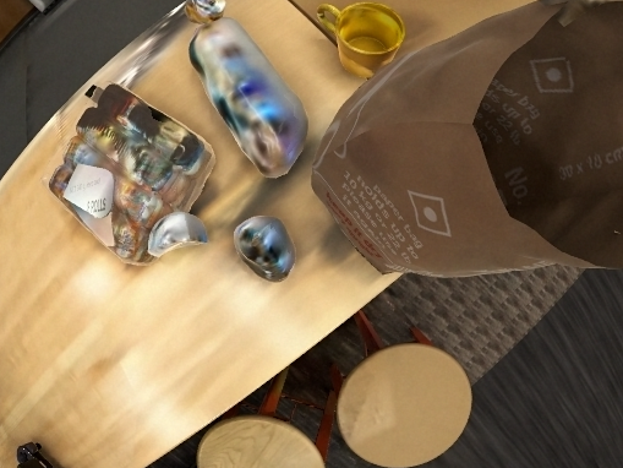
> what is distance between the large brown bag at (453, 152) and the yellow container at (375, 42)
41.5 cm.
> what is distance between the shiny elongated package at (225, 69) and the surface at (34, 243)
44.9 cm.
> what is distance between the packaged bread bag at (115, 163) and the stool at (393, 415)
76.2 cm.
